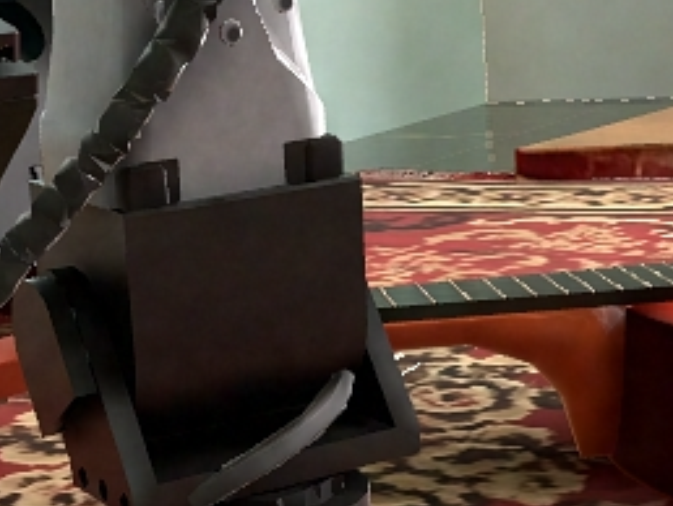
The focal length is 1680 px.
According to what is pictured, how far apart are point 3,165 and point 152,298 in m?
0.31

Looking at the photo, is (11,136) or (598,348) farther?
(11,136)

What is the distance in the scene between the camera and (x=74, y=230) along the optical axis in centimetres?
42.1

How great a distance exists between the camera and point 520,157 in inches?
55.96

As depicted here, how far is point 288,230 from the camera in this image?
41.7cm

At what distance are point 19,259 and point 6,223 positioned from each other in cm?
56.9

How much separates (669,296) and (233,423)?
0.809 feet

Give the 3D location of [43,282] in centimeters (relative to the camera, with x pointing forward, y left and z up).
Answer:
(41.5, 7.3, -0.7)

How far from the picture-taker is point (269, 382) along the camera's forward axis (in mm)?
426

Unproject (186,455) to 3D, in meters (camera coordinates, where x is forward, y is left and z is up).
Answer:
(0.421, 0.038, -0.051)

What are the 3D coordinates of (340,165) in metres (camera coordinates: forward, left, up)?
(0.425, -0.001, 0.022)

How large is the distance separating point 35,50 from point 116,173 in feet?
2.43

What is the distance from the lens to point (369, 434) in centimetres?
42.8

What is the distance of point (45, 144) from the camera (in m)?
0.43

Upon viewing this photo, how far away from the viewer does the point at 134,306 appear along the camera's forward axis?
0.40m

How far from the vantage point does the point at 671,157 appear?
137.9 cm

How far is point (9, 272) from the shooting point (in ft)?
1.26

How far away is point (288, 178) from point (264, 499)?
0.08m

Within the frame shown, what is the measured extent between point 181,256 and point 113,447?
0.05 metres

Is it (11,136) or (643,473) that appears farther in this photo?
(11,136)
